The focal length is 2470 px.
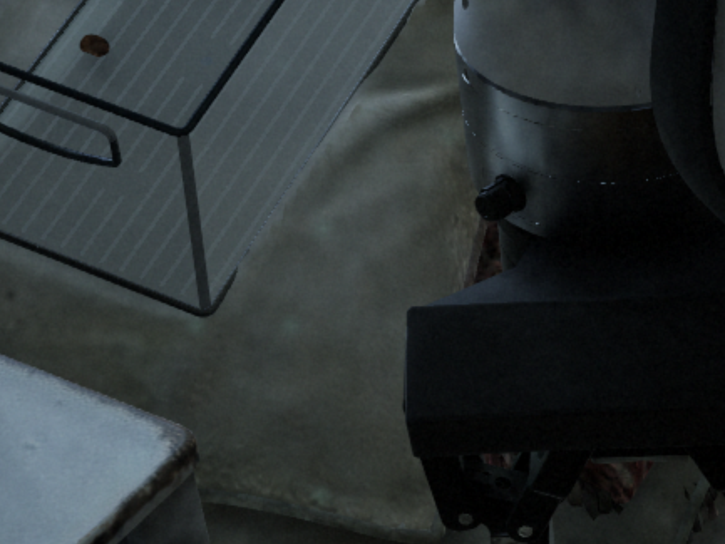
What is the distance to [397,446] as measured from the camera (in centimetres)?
100.9

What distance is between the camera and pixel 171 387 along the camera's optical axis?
1.021 metres

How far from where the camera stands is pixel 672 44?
52.9 centimetres

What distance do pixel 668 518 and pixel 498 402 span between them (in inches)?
17.36

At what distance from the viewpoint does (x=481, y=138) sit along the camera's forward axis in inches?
26.36

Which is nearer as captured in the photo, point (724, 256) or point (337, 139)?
point (724, 256)

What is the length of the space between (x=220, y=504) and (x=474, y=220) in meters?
0.166

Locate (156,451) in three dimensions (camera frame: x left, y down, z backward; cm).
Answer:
(6.3, 5.5, -76.1)

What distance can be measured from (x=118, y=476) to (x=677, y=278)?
0.199m

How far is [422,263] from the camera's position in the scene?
104.5cm

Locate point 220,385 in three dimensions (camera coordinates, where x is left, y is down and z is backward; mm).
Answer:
(59, 47, -1019)

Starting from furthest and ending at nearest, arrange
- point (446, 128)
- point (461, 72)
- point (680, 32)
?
point (446, 128) → point (461, 72) → point (680, 32)

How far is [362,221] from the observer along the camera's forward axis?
1.045 meters

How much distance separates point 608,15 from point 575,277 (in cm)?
7.3

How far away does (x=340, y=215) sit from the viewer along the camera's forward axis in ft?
3.432

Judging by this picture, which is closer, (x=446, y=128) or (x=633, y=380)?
(x=633, y=380)

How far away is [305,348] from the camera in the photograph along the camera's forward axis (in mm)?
1016

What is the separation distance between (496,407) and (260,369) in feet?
1.300

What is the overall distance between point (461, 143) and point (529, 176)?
43.4 cm

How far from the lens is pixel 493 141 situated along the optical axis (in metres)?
0.664

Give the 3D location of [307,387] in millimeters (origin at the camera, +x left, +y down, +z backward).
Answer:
(23, 47, -1013)

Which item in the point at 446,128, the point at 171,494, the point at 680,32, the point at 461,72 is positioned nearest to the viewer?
the point at 680,32

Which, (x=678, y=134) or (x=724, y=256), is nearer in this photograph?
(x=678, y=134)
